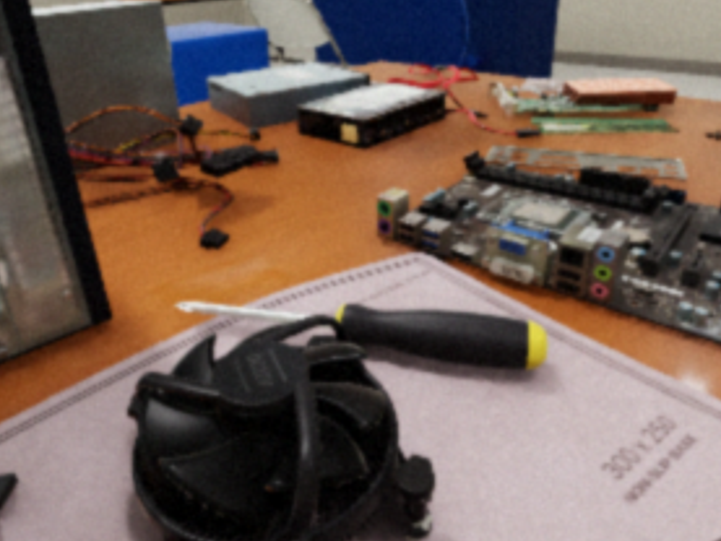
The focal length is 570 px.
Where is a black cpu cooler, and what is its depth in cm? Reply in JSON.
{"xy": [204, 472], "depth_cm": 16.5}
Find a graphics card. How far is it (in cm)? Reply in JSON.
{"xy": [612, 92], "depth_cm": 63.7}
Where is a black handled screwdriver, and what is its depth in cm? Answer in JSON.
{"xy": [514, 352], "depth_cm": 24.9}
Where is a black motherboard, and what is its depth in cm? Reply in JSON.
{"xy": [571, 219], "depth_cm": 38.7}
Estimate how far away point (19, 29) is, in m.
0.245
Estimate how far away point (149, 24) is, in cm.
58.4
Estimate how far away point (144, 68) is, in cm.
59.0
